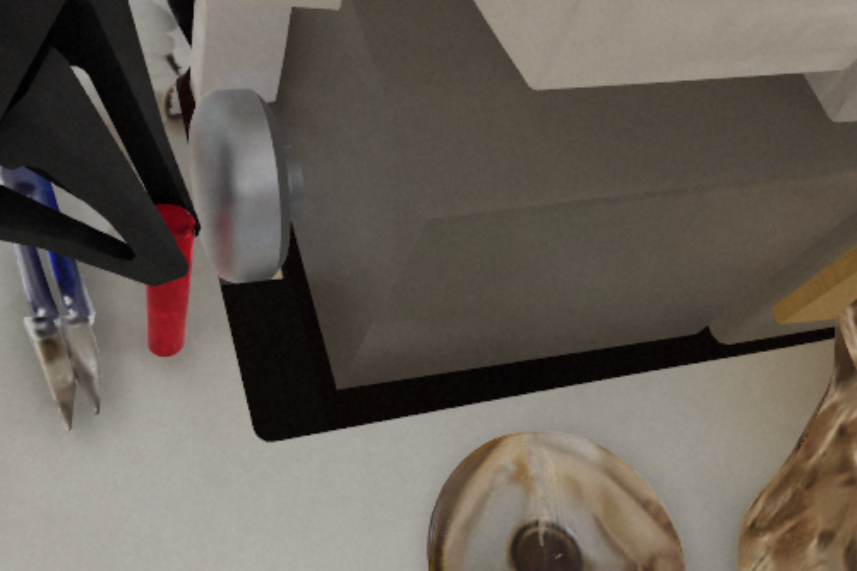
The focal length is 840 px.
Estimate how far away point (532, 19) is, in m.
0.210
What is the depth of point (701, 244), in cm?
27.6
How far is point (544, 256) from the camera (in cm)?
25.0
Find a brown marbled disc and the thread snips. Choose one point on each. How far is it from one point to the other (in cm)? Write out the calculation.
Brown marbled disc: at (581, 539), depth ≈ 29.7 cm
Thread snips: at (60, 379), depth ≈ 27.1 cm
Offset in the image plane ≈ 18.2 cm
Depth offset = 29.7 - 27.1 = 2.6 cm
Total distance = √(offset in the image plane² + depth offset²) = √(18.2² + 2.6²) = 18.4 cm
